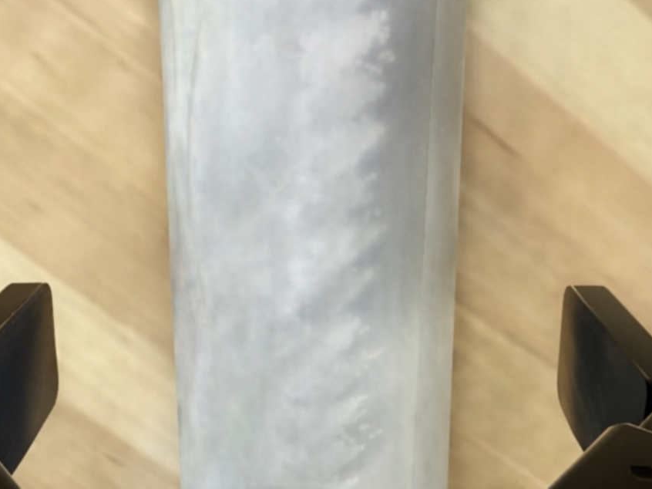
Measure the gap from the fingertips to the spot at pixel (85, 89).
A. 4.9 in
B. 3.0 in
B.
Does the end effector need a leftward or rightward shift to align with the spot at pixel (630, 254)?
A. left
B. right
B.
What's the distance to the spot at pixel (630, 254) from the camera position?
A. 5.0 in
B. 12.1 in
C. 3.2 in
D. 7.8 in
D.
